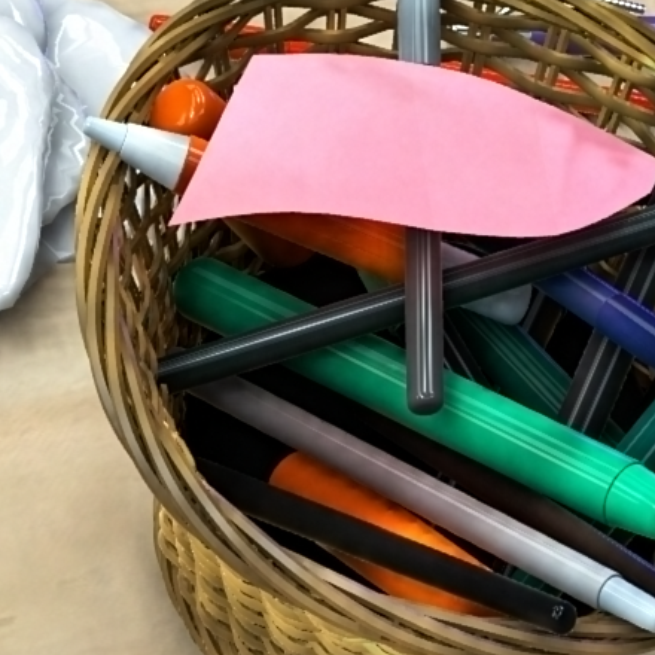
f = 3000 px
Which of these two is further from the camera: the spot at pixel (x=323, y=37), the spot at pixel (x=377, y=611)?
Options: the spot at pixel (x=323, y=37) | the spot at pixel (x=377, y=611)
the spot at pixel (x=323, y=37)
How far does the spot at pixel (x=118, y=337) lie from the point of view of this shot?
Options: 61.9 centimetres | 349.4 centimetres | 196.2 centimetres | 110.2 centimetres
61.9 centimetres
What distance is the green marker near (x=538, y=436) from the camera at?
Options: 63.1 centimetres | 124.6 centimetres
63.1 centimetres
